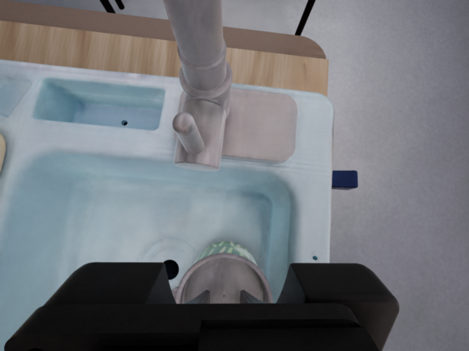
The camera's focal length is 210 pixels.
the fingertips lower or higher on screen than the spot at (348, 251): Lower.
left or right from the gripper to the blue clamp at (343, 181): Right.
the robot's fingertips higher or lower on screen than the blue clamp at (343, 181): Lower.
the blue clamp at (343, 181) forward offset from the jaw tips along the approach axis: 7.2 centimeters.
